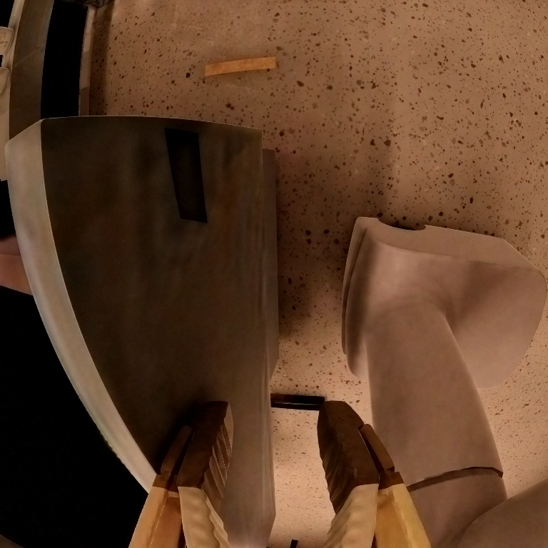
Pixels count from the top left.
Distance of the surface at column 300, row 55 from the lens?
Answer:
approximately 0.601 meters
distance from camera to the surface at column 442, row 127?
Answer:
approximately 0.588 meters
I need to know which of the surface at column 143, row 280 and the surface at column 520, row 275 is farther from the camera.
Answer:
the surface at column 520, row 275
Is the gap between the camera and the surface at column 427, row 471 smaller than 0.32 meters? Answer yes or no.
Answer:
yes
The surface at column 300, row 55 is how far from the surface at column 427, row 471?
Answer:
approximately 0.901 meters
